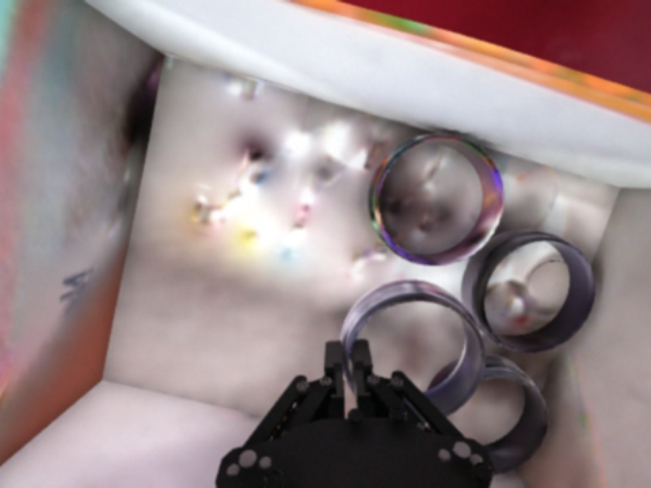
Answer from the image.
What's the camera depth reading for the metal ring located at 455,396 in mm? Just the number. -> 174
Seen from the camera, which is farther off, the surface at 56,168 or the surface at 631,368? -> surface at 631,368
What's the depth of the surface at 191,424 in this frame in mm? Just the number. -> 204
